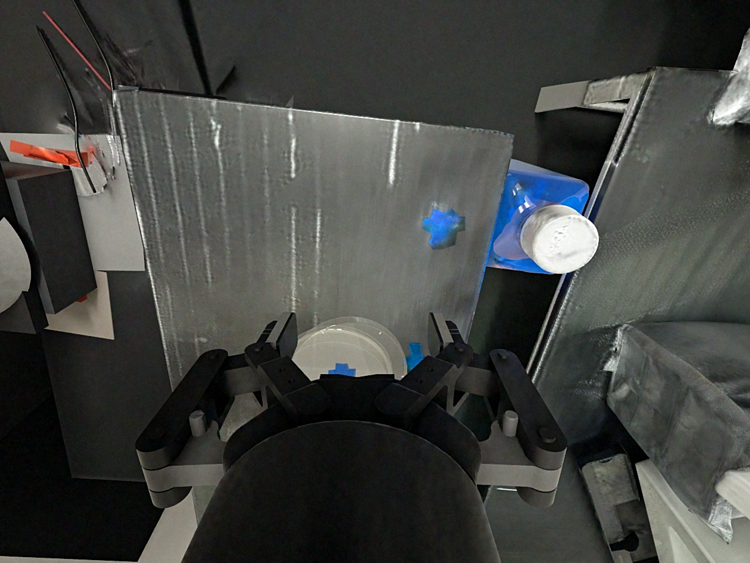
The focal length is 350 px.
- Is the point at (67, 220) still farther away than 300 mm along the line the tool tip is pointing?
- No
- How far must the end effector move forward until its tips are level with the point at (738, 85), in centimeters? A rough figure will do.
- 5 cm
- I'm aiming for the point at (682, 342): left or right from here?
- Right
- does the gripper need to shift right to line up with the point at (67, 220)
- No
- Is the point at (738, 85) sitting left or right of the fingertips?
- Right
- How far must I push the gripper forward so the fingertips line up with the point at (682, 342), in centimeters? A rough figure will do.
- 3 cm
